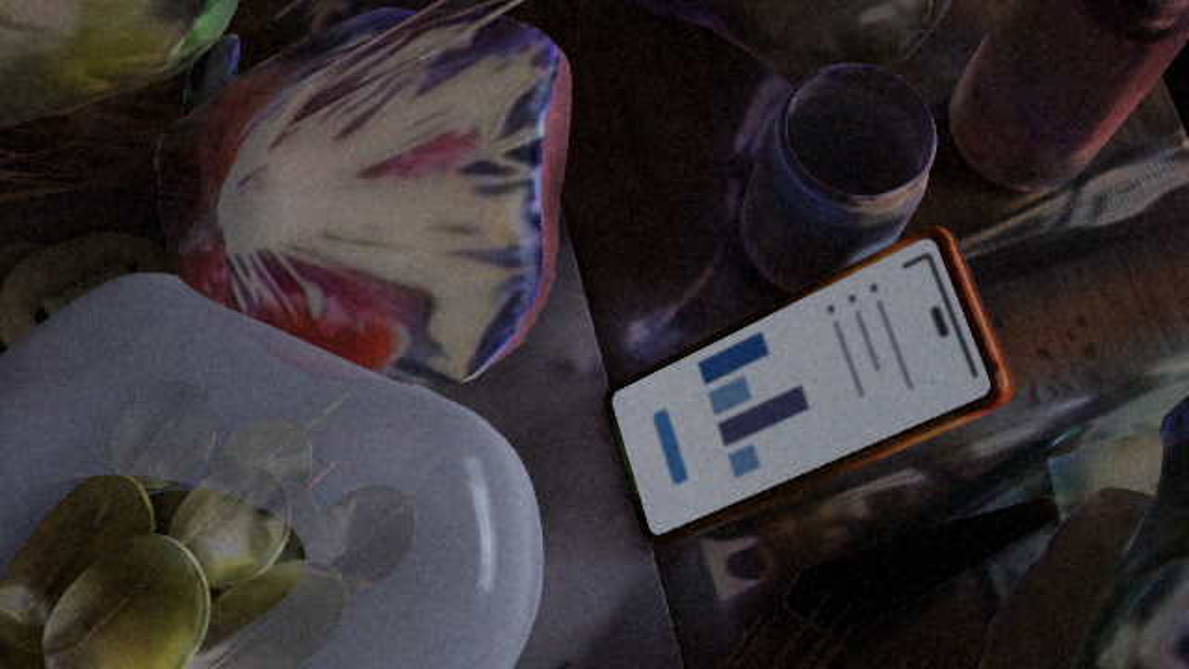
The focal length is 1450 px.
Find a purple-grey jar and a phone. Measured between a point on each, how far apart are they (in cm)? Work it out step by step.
Purple-grey jar: pixel (875, 149), depth ≈ 66.4 cm
Phone: pixel (723, 420), depth ≈ 60.6 cm
Gap in the image plane ≈ 14.2 cm
Depth gap = 66.4 − 60.6 = 5.8 cm
Straight-line distance = √(gap in the image plane² + depth gap²) = √(14.2² + 5.8²) = 15.3 cm
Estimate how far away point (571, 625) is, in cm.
61.8
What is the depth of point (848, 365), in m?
0.576
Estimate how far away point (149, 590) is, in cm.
59.0
